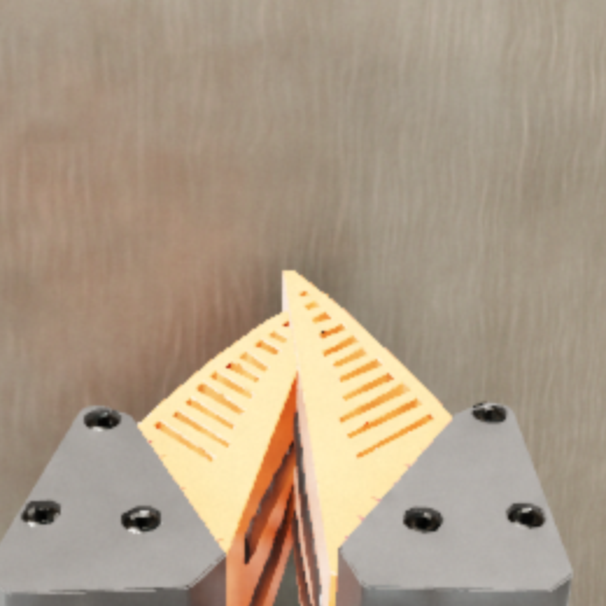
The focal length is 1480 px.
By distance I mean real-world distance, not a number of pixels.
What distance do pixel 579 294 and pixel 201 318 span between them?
68mm

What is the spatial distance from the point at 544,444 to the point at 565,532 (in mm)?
19

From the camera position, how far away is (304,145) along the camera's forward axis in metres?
0.20

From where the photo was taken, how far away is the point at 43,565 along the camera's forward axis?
0.462ft

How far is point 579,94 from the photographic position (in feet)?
0.72

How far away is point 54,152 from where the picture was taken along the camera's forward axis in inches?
7.04

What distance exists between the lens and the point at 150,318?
194 millimetres

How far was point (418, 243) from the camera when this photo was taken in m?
0.21

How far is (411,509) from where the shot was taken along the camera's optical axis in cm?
14.9

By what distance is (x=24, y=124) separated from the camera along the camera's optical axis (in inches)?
6.90

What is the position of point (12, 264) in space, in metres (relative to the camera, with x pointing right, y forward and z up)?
(-0.035, 0.181, 0.005)

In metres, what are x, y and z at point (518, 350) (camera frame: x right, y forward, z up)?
(0.034, 0.232, -0.007)

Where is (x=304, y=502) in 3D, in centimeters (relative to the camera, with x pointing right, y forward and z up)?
(0.0, 16.9, -2.2)

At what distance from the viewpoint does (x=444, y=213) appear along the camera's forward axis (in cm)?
21.4
